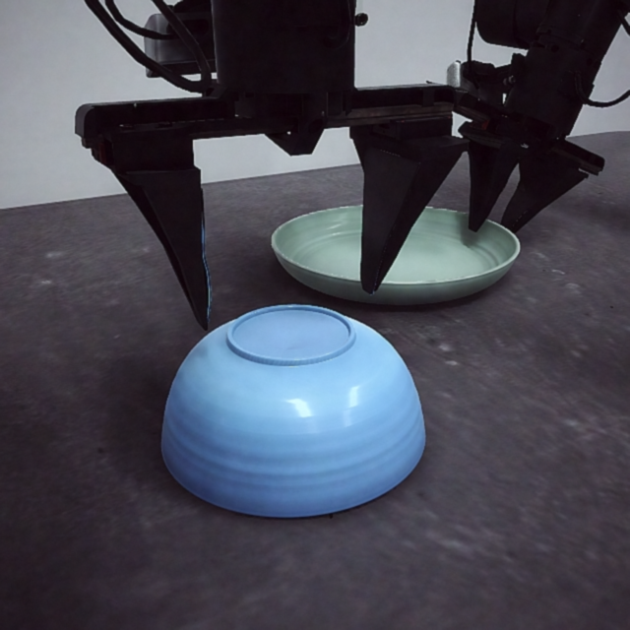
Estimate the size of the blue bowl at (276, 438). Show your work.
Actual size ~ 12.2 cm
Opposite edges: (164, 410), (422, 410)
Size in pixels = 422 - 164 = 258 px
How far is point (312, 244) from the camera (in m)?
0.612
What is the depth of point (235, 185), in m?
0.844
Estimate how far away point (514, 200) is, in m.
0.600
